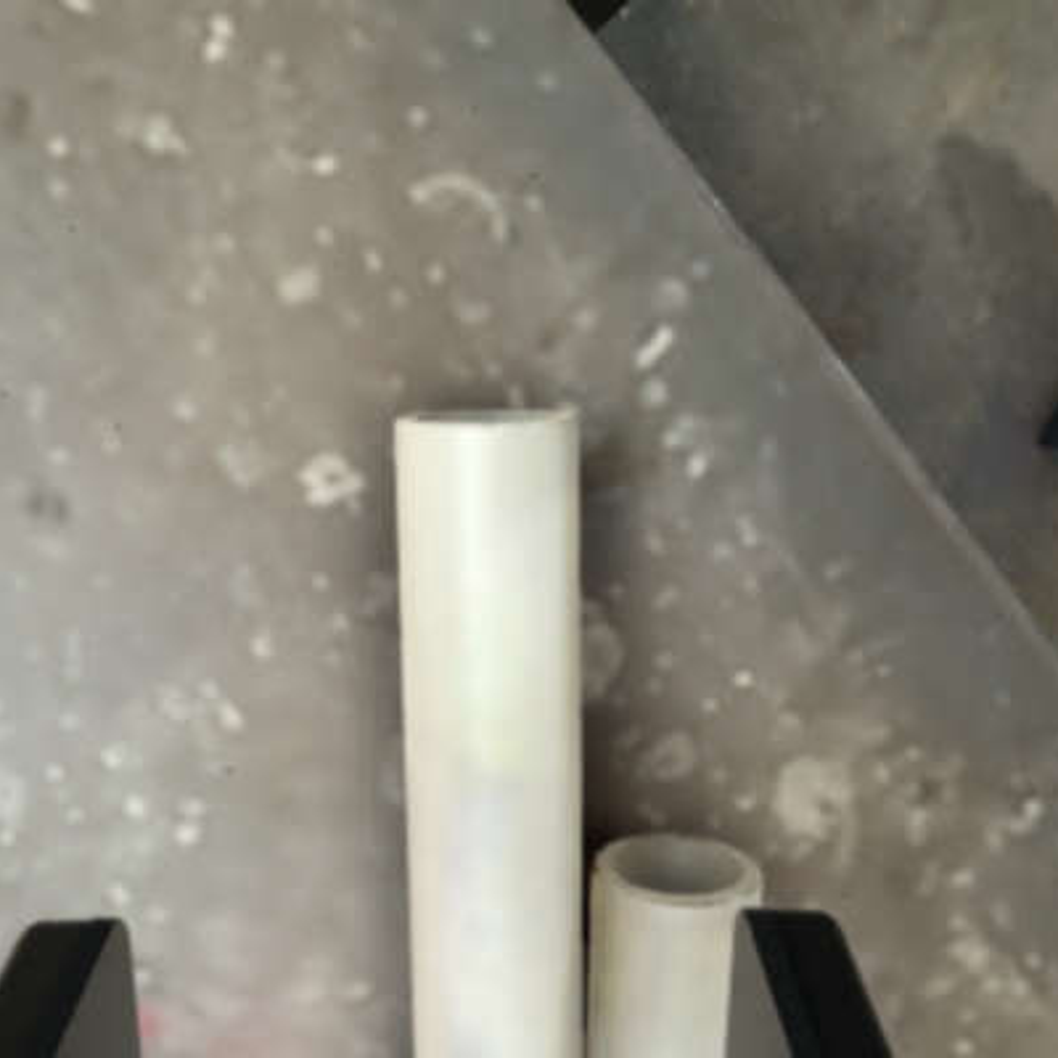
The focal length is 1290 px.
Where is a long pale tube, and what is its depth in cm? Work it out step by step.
Pixel: (482, 720)
Opposite edges: (405, 734), (581, 733)
Span in pixels = √((581 − 405)² + (734 − 733)²) = 176 px
Physical span ≈ 2.2 cm
Distance from the camera = focal length × physical span ÷ span in pixels = 1290 × 2.2 ÷ 176 = 16.1 cm
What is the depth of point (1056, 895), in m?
0.19
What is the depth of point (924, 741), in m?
0.18
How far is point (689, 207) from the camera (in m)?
0.17
